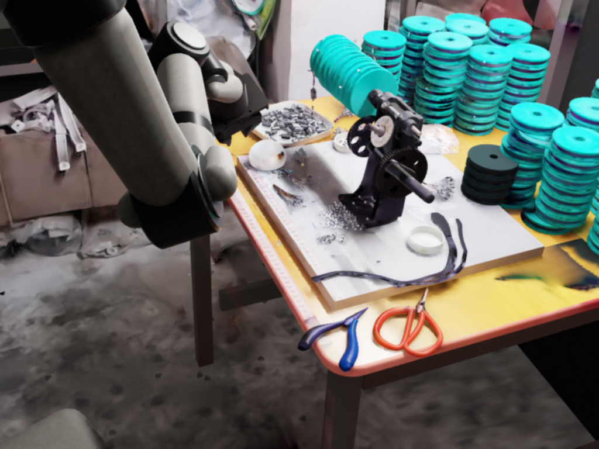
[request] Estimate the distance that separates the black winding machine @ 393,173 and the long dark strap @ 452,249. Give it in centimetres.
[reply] Looks like 14.9 cm.
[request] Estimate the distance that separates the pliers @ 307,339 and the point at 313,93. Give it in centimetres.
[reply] Looks like 45.7 cm.
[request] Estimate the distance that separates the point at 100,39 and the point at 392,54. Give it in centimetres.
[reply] Looks like 85.3 cm.
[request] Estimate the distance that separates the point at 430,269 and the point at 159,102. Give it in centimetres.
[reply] Looks like 52.2 cm.
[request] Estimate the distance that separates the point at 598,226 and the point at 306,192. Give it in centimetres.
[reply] Looks like 43.5 cm.
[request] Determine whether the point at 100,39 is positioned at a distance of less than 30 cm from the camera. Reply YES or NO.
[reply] NO
